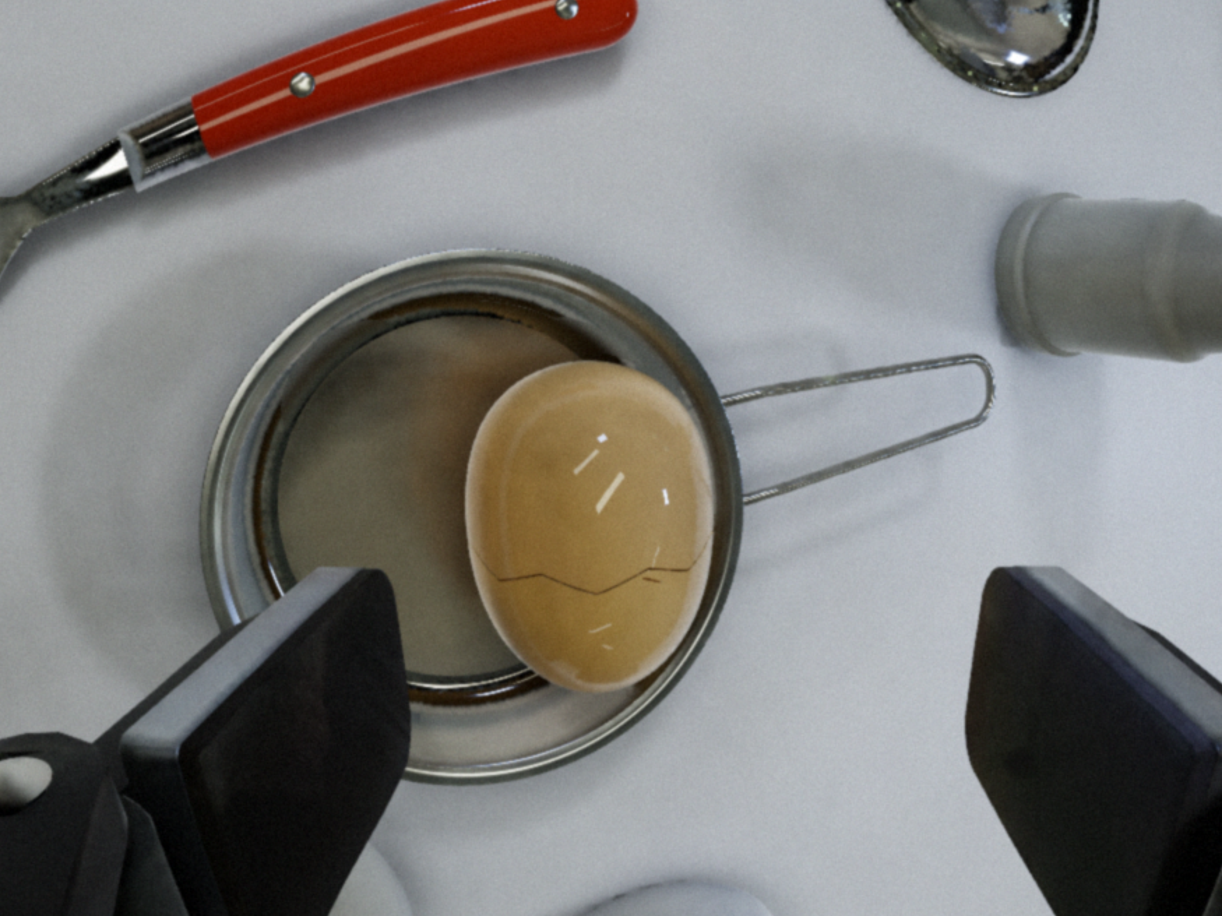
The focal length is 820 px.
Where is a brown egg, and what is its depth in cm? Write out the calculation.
Pixel: (612, 655)
Opposite edges: (491, 620), (697, 609)
Size in the image = √((697 - 491)² + (620 - 609)²) = 206 px
True size ≈ 3.6 cm
Distance from the camera = focal length × true size / size in the image = 820 × 3.6 / 206 = 14.3 cm
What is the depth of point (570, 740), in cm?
15.6
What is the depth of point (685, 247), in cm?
16.8
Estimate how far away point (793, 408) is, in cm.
18.7
